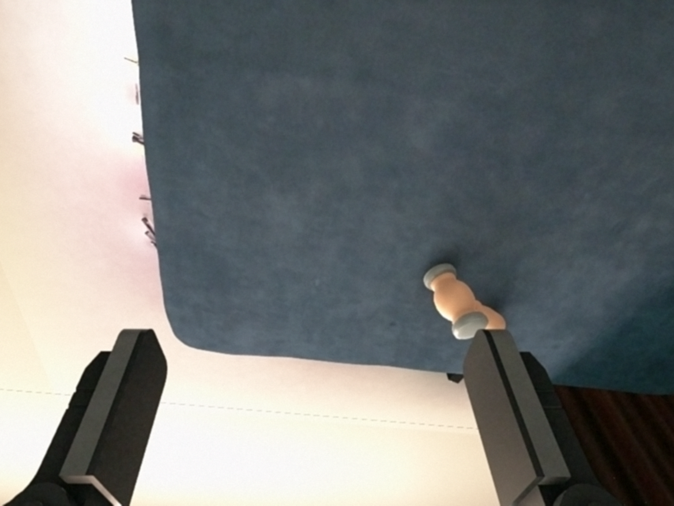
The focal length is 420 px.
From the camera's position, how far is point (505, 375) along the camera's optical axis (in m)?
0.099

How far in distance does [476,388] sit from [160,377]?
0.280 feet

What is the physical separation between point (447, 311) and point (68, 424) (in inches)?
13.54

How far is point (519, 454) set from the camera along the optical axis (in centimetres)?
8.9

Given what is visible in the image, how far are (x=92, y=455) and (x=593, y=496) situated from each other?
0.315ft

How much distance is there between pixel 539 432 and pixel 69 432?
100mm

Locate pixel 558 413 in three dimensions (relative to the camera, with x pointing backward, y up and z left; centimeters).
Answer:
(-9.7, -3.6, -4.9)

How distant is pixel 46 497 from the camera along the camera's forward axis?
7.4cm

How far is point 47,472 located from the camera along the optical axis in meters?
0.082

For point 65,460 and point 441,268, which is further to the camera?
point 441,268

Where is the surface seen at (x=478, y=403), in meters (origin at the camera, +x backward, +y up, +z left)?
(-0.111, -0.040, -0.037)

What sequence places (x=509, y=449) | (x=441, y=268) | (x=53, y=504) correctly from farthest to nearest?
1. (x=441, y=268)
2. (x=509, y=449)
3. (x=53, y=504)

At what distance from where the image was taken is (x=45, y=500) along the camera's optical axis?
7.4cm

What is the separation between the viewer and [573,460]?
0.292 feet

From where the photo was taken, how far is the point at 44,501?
74mm

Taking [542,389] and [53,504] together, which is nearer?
[53,504]

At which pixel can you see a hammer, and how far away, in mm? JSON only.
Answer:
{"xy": [456, 300], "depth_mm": 388}

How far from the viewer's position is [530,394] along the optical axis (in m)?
0.095
